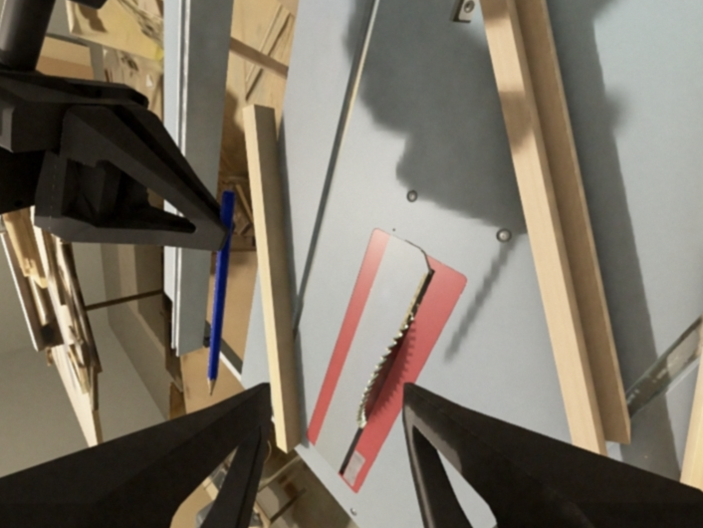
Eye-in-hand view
(1) camera to the blade insert at (x=393, y=287) distance pls
Report lengths in cm. Number only.
Solution: 31
(2) Which is closer: the saw blade at (x=377, y=380), pixel (x=675, y=336)?
Solution: pixel (x=675, y=336)
(3) Is pixel (x=607, y=205) further away from the camera than pixel (x=378, y=216)?
Solution: no
(4) For this image, determine the depth of the thin pale wooden strip at (x=551, y=231). Report lengths in cm. Number only.
Solution: 18
(5) Who's closer to the camera, pixel (x=361, y=243) or pixel (x=225, y=216)?
Solution: pixel (x=225, y=216)
(6) Work out how far pixel (x=200, y=52) is from the camera's viewpoint. Report lengths in cm. Number only.
Solution: 37
